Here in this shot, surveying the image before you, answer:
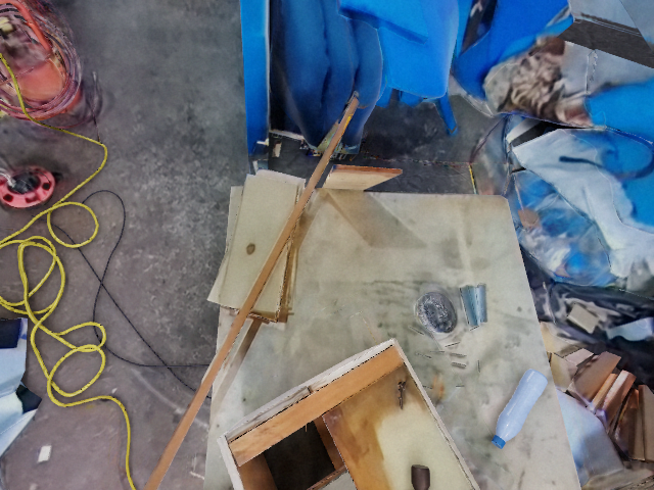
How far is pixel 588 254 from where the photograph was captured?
1.622 meters

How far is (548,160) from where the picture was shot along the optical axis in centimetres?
172.6

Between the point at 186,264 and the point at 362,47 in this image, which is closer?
the point at 362,47

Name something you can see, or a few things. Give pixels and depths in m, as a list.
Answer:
- light blue bottle (511, 425): 0.895 m
- long brown wood strip (159, 466): 0.736 m
- wood offcut (587, 389): 1.498 m
- plywood panel (264, 210): 1.014 m

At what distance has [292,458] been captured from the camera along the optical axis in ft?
2.788

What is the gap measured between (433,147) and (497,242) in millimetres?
979

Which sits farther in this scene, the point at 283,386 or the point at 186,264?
the point at 186,264

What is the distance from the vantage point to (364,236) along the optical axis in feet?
3.652

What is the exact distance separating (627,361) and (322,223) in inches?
62.20

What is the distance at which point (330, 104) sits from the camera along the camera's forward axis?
135.8 centimetres

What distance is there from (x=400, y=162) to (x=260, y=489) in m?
1.660

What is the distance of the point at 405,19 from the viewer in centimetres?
136.3

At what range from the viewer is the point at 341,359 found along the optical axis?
37.62 inches

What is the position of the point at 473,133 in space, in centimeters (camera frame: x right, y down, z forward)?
(88.3, -67.3, 205.7)

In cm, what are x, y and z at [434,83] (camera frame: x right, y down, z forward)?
(44.2, -66.4, 140.1)

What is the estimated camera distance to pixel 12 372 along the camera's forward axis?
1264mm

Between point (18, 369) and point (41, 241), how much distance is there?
532 mm

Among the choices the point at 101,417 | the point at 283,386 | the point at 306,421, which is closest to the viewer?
the point at 306,421
